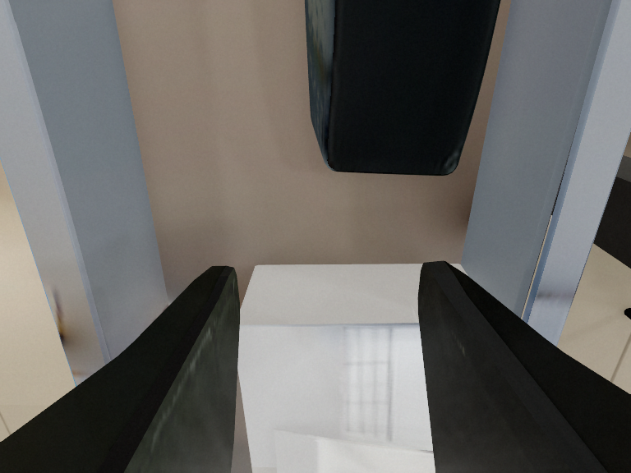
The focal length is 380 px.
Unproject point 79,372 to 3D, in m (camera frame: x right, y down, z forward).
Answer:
(-0.063, 0.036, 0.101)

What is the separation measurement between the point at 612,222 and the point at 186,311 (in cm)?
24.8

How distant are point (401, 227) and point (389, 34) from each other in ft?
0.19

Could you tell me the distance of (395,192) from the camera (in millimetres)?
119

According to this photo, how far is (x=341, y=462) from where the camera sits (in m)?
0.11

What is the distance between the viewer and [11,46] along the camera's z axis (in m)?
0.07

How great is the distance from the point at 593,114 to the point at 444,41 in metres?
0.03

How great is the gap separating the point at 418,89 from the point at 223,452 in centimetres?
8.5

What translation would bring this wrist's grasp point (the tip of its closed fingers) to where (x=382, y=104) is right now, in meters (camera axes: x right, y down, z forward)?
(0.013, -0.049, 0.014)

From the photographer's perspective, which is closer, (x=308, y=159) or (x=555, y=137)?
(x=555, y=137)

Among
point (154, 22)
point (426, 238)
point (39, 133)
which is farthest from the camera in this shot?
point (426, 238)

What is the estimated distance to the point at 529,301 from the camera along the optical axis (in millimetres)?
89

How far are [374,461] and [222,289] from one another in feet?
0.25

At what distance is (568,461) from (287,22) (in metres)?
0.10

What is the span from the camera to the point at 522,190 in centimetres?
9.0

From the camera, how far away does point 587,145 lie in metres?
0.07

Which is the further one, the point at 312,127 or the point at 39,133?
the point at 312,127

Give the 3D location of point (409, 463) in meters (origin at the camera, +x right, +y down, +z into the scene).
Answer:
(0.026, 0.063, 0.105)

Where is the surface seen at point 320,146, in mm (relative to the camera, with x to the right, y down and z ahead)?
(1, -24, 102)

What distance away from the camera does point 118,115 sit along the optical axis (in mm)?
103

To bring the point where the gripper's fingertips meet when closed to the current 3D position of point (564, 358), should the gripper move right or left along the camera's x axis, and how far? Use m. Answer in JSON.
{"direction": "right", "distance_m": 0.026}

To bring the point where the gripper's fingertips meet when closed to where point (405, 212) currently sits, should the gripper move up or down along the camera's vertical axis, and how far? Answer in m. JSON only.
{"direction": "up", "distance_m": 0.025}

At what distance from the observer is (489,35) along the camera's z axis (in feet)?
0.28

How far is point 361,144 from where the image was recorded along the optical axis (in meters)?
0.10

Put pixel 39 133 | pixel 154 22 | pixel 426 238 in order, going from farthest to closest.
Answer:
pixel 426 238 > pixel 154 22 > pixel 39 133

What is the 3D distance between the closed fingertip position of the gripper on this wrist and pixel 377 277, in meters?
0.05

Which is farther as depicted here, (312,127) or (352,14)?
(312,127)
